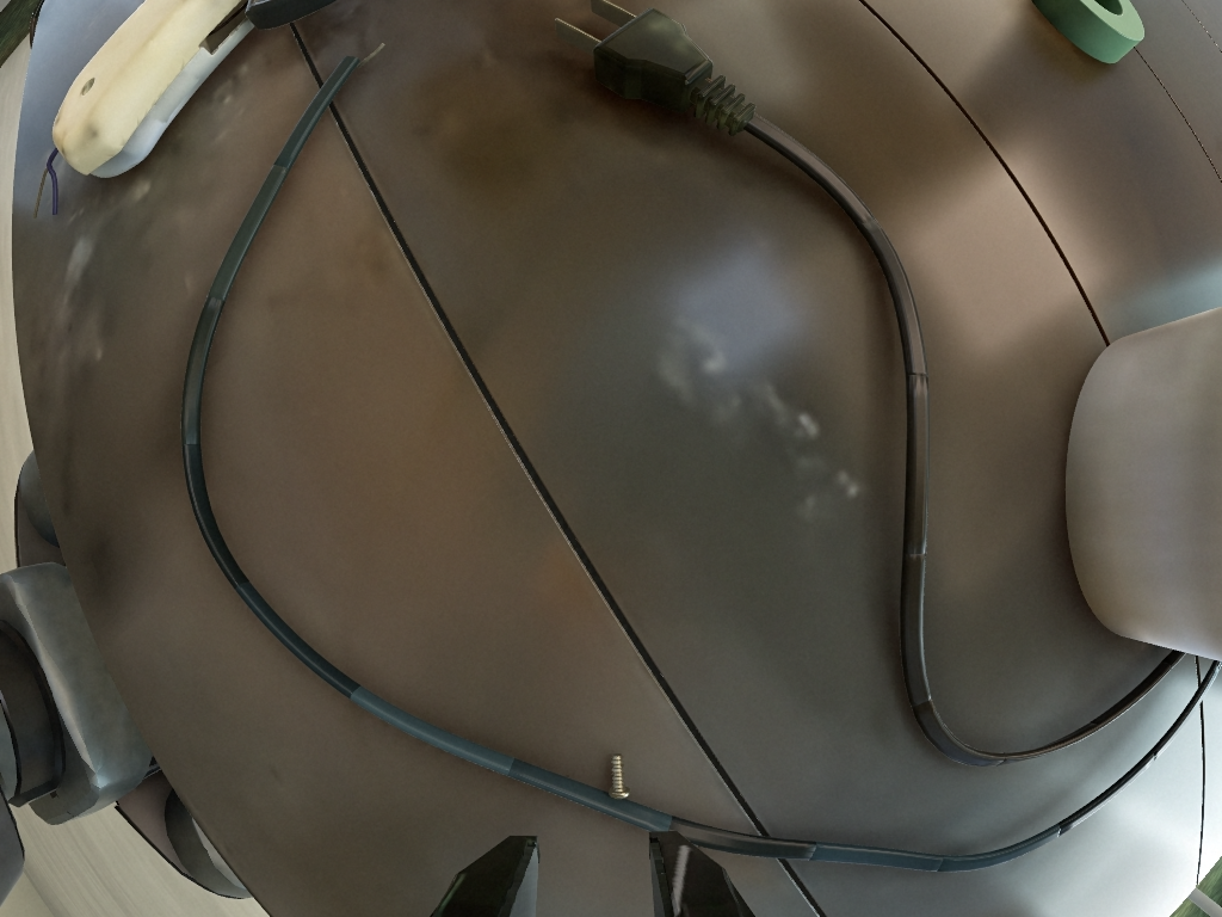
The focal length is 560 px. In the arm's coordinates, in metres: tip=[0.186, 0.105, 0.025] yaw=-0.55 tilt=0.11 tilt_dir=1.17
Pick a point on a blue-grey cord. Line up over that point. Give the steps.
Blue-grey cord: at (592, 794)
Where the gripper would land: (602, 770)
Error right in the picture ≈ -0.002 m
Error up in the picture ≈ -0.004 m
Picture right, in the arm's axes = (cos(yaw), sin(yaw)) = (cos(-0.55), sin(-0.55)) = (0.853, -0.523)
Picture up, in the arm's axes = (-sin(yaw), cos(yaw)) = (0.523, 0.853)
Move = error right * picture right + error up * picture up = -0.002 * (0.853, -0.523) + (-0.004) * (0.523, 0.853) = (-0.004, -0.002) m
New position = tip + move = (0.186, 0.105) + (-0.004, -0.002) = (0.182, 0.103) m
Length of the move = sqrt((-0.004)^2 + (-0.002)^2) = 0.004 m
Lined up to begin with (within 0.02 m)? 0.004 < 0.02, so yes
